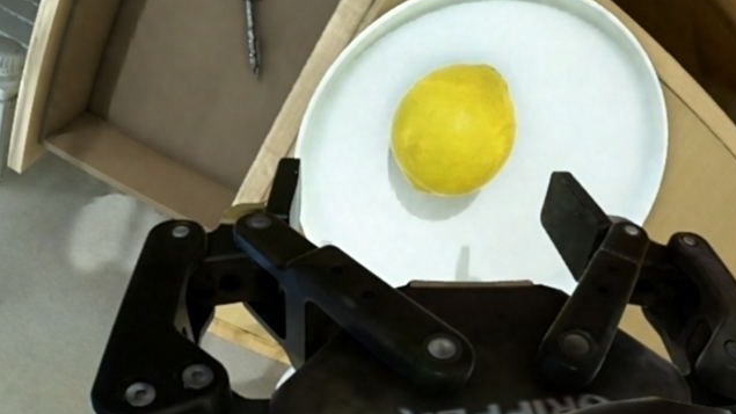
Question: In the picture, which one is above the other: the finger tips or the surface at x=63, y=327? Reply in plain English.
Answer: In the picture, the finger tips are above the surface at x=63, y=327.

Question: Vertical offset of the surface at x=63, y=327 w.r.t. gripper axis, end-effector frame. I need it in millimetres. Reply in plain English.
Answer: The gripper's vertical error to the surface at x=63, y=327, expressed in its own frame, is 253 mm down.

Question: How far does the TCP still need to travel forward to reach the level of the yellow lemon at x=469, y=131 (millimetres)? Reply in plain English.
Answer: In the pointing direction, the distance still to close between the jaws and the yellow lemon at x=469, y=131 is 56 mm.

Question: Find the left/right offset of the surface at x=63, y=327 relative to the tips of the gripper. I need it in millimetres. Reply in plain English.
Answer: In the left-right direction, the surface at x=63, y=327 is displaced from the claw by 315 mm left.

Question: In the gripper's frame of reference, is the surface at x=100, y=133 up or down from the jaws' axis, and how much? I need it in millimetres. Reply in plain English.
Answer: For the arm to point straight at the surface at x=100, y=133, its up/down shift in the tool frame is 100 mm down.

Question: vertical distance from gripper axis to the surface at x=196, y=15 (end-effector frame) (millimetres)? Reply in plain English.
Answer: Relative to where the jaws point in the wrist view, the surface at x=196, y=15 is 18 mm up.

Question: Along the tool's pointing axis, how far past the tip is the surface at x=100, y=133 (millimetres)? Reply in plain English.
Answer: Along the tool axis, the surface at x=100, y=133 sits beyond the tool tip by 278 mm.

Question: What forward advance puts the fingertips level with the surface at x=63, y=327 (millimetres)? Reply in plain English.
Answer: The approach depth from the fingertips to the surface at x=63, y=327 is about 132 mm.

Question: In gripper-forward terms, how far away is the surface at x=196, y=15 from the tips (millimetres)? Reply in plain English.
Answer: Along the tool axis, the surface at x=196, y=15 sits beyond the tool tip by 305 mm.

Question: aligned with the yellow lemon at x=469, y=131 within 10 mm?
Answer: No.

